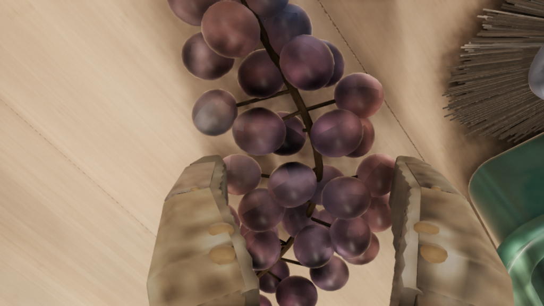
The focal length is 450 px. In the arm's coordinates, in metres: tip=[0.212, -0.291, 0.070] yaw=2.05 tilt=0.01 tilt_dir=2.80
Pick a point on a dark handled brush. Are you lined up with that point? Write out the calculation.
Dark handled brush: pixel (526, 56)
Spot straight below the gripper: (301, 130)
Error right in the image ≈ 0.087 m
Error up in the image ≈ 0.047 m
Image right, in the arm's axes = (cos(yaw), sin(yaw)) = (cos(2.05), sin(2.05)) = (-0.461, 0.887)
Image up, in the arm's axes = (-sin(yaw), cos(yaw)) = (-0.887, -0.461)
Move = error right * image right + error up * image up = 0.087 * (-0.461, 0.887) + 0.047 * (-0.887, -0.461) = (-0.082, 0.056) m
Target = tip + move = (0.212, -0.291) + (-0.082, 0.056) = (0.130, -0.235) m
Length of the move = sqrt((-0.082)^2 + 0.056^2) = 0.099 m
Lined up (within 0.02 m)? 0.099 >= 0.02, so no
